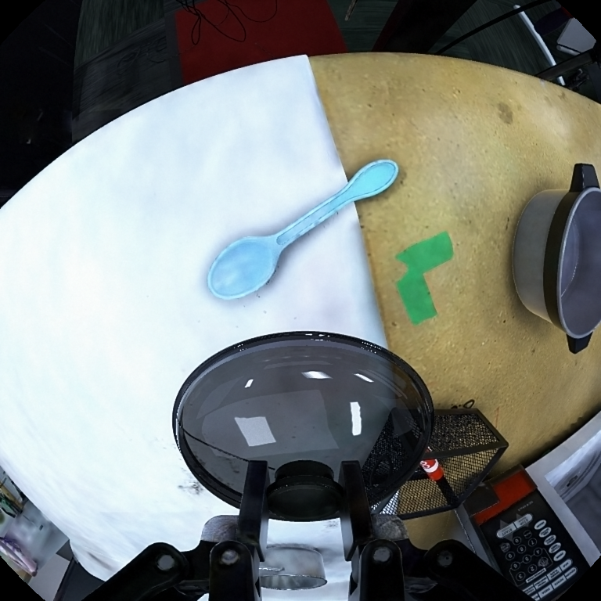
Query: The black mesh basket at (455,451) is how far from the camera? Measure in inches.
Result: 6.4 inches
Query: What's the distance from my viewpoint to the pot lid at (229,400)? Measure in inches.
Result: 3.4 inches
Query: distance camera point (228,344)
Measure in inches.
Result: 7.7 inches
